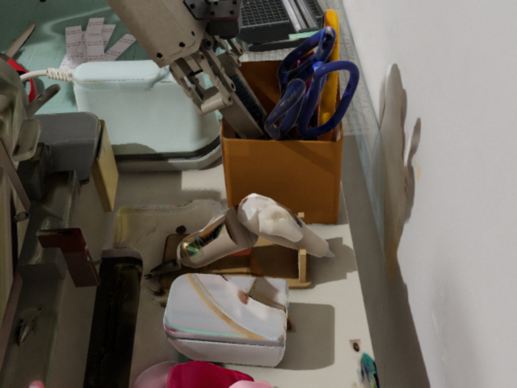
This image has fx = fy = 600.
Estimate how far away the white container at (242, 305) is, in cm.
51.0
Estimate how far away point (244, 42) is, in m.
0.865
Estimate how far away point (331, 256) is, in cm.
59.6
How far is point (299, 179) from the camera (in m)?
0.584
